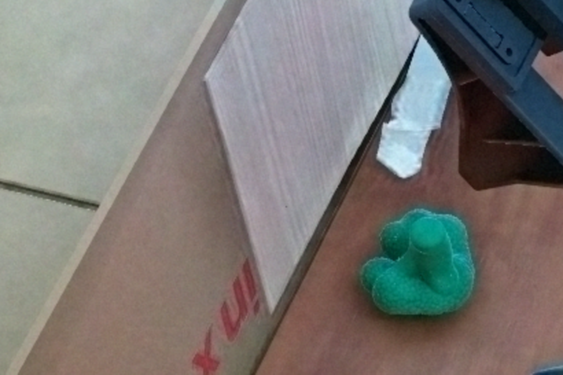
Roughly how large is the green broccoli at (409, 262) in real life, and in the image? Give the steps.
True size ≈ 4.7 cm
Edges: (366, 262), (472, 262)
Apparent size = 472 − 366 = 106 px
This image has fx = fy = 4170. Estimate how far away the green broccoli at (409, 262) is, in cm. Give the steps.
Distance from the camera = focal length × true size ÷ apparent size = 4170 × 4.7 ÷ 106 = 184.9 cm
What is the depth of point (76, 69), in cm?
200.9
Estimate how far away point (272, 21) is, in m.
1.833
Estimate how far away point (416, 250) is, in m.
1.846
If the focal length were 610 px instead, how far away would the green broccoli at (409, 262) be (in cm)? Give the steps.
Distance from the camera = focal length × true size ÷ apparent size = 610 × 4.7 ÷ 106 = 27.0 cm
